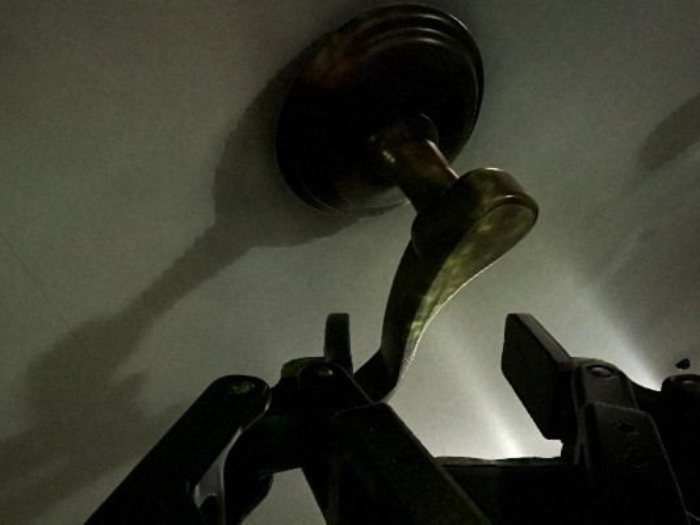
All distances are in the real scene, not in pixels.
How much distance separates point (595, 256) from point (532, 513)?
22.9 cm

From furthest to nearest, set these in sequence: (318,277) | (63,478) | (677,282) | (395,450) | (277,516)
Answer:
1. (277,516)
2. (677,282)
3. (63,478)
4. (318,277)
5. (395,450)

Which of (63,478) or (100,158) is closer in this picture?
(100,158)

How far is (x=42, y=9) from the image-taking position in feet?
0.330

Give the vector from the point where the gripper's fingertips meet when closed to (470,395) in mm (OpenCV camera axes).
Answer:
(64, 75, 209)

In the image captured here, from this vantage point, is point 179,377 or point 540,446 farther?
point 540,446

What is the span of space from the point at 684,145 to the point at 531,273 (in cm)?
8.8

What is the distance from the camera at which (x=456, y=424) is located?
42.0 cm

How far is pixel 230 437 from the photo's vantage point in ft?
0.323

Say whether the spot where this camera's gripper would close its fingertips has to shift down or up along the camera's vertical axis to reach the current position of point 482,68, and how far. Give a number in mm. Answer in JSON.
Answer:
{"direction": "up", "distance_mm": 80}

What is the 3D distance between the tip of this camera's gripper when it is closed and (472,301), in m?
0.104

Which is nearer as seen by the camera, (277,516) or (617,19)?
(617,19)

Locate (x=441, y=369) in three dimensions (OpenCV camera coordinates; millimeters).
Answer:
(58, 68, 320)

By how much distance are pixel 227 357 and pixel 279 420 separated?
115 millimetres

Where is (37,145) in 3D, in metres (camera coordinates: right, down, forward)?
(-0.076, -0.028, 0.120)

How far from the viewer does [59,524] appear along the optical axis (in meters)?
0.281

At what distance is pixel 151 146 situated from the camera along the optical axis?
132 mm

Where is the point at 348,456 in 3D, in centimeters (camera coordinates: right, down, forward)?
(0.0, 3.5, 9.1)

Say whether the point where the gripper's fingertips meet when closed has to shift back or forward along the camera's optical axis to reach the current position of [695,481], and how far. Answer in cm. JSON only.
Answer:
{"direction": "back", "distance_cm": 5.4}

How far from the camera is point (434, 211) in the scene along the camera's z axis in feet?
0.374

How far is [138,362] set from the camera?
0.651 ft

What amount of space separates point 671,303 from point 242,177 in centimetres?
37.2

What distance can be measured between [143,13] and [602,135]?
0.565 ft

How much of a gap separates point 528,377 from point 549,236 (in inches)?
4.64

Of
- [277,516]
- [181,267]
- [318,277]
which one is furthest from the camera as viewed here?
[277,516]

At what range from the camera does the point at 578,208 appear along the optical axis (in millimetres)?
237

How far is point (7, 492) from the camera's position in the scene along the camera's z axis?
9.22 inches
